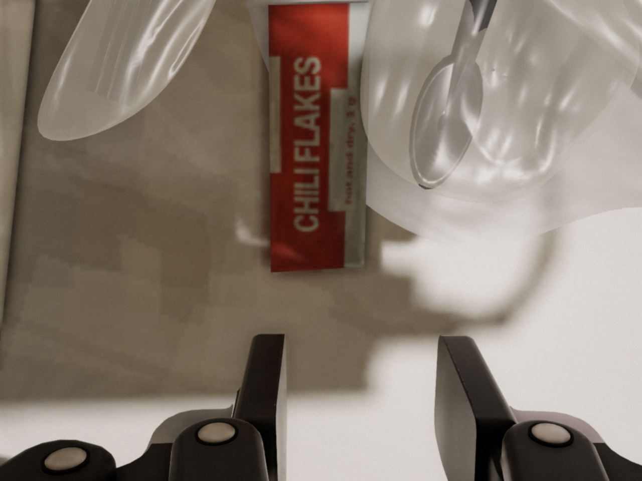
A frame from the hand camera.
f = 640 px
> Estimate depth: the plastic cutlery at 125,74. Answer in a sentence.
I'd say 5.9 inches.
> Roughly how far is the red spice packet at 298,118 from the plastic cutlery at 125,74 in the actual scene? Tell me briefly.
Somewhere around 1.6 inches.
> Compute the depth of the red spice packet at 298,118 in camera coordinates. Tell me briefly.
6.2 inches, roughly.
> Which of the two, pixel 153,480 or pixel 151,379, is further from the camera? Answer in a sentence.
Pixel 151,379 is the more distant one.
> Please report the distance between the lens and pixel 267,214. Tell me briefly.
Estimated at 6.6 inches.
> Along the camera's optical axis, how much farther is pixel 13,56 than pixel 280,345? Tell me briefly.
1.0 inches more distance.
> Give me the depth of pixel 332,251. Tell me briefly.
Estimated at 6.6 inches.
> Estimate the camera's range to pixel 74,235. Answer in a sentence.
The depth is 6.6 inches.
